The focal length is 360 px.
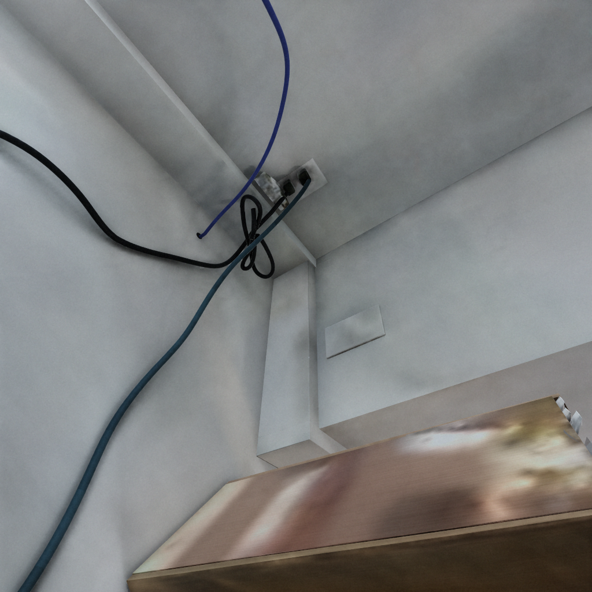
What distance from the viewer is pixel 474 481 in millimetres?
255

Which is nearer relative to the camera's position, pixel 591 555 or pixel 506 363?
pixel 591 555

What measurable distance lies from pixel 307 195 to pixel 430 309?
352mm

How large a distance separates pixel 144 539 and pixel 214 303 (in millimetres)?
361

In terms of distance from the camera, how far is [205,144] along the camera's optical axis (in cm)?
66.1

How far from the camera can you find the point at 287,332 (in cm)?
71.3

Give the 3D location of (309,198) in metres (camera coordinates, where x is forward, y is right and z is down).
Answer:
(0.766, 0.027, -0.205)

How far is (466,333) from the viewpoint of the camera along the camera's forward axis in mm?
509

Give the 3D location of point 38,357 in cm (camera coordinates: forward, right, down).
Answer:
(36.8, -26.1, 6.2)

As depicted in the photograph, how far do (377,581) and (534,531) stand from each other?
105 mm

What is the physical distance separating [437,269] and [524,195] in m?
0.184

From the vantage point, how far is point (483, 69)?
60.0cm

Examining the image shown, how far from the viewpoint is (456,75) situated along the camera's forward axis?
1.992 feet

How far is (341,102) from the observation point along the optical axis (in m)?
0.639

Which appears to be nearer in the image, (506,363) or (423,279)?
(506,363)

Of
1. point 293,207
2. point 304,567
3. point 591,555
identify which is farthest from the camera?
point 293,207

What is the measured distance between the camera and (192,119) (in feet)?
2.118
